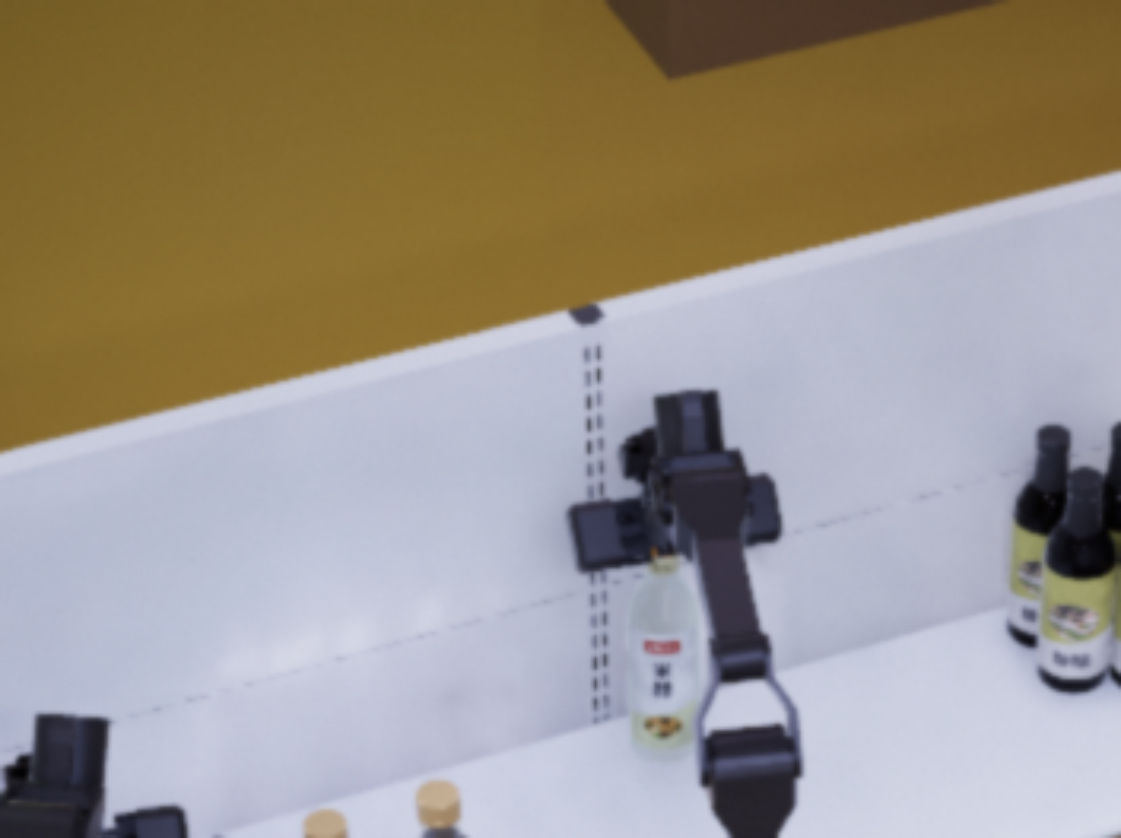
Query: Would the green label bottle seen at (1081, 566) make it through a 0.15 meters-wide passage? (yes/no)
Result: yes
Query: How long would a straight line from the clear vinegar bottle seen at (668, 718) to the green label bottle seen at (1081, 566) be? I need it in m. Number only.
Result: 0.42
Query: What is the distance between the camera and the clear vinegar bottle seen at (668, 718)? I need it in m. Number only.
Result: 3.76
